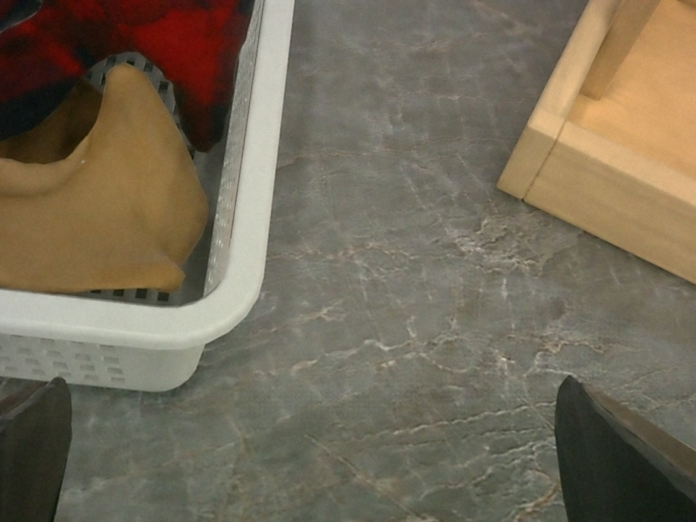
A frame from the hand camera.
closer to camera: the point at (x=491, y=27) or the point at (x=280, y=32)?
The point at (x=280, y=32).
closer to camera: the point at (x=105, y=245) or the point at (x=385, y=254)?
The point at (x=105, y=245).
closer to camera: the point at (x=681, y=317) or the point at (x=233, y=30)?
The point at (x=233, y=30).
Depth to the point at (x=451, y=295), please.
0.416 metres.
